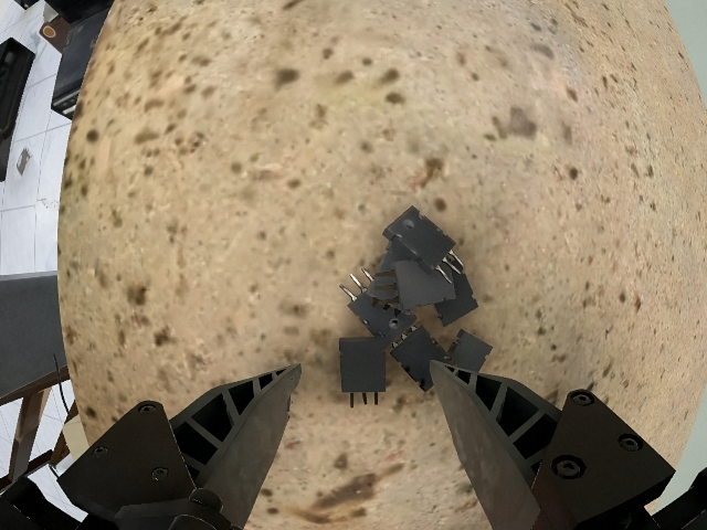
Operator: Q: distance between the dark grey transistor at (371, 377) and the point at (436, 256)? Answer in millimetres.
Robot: I get 58mm.
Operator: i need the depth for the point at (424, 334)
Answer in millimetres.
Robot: Its depth is about 134mm.
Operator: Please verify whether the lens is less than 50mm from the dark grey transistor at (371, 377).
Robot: No.
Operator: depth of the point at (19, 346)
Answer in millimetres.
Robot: Roughly 190mm.
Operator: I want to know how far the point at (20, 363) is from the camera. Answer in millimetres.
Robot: Looks like 188mm.
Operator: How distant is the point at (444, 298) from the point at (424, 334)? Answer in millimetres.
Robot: roughly 19mm
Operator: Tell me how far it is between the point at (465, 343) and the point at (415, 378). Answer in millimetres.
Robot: ~28mm
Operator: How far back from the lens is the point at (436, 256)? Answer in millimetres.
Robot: I'd say 123mm.
